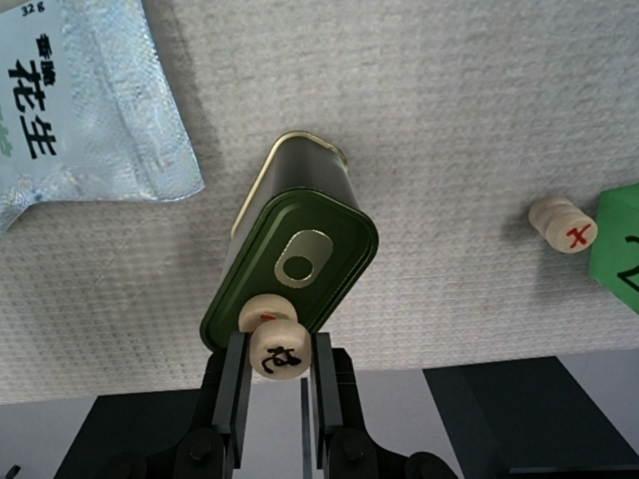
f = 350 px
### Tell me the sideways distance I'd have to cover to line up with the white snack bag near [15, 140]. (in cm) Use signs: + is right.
-12.8

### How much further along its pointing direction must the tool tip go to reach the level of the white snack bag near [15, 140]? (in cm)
7.6

